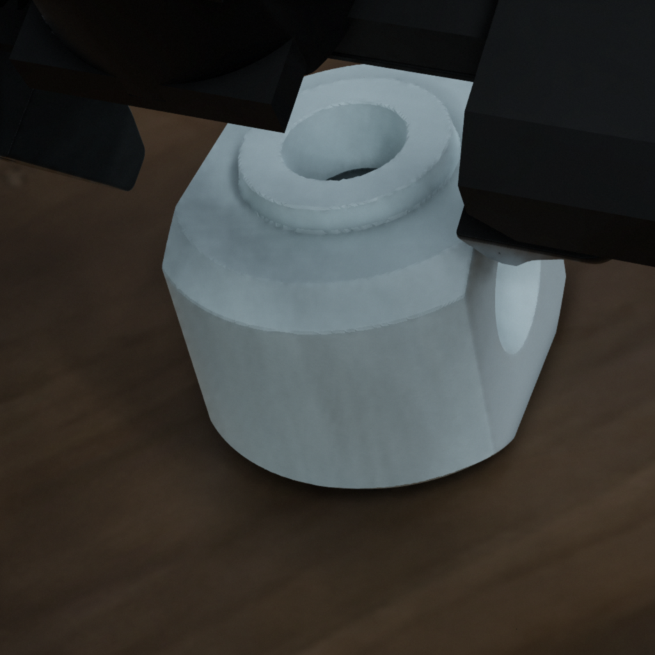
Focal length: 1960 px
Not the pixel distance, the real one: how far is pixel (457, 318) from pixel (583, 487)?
55 millimeters
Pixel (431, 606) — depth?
420 millimeters
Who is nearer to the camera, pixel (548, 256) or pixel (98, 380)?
pixel (548, 256)
